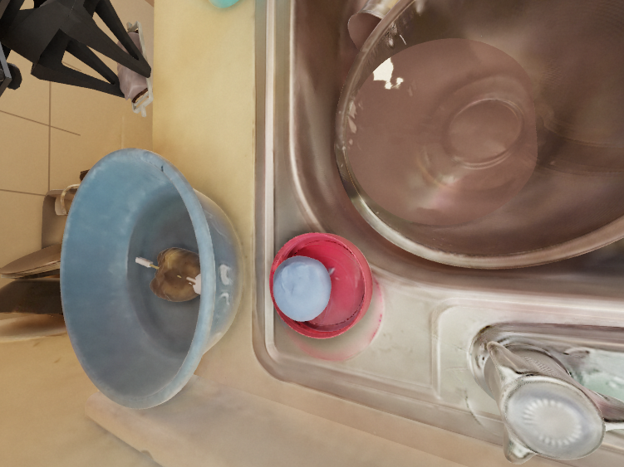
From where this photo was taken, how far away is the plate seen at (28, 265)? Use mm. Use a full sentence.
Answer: The distance from the camera to the plate seen at (28, 265) is 620 mm.
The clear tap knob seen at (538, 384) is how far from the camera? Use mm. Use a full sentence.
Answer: The range from the camera to the clear tap knob seen at (538, 384) is 128 mm.
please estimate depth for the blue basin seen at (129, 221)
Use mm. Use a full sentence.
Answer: The picture puts the blue basin seen at (129, 221) at a depth of 327 mm.
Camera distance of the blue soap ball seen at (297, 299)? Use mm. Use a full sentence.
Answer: Seen from the camera, the blue soap ball seen at (297, 299) lies at a depth of 223 mm.
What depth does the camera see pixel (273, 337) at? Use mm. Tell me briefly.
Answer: The z-distance from the camera to pixel (273, 337) is 263 mm.
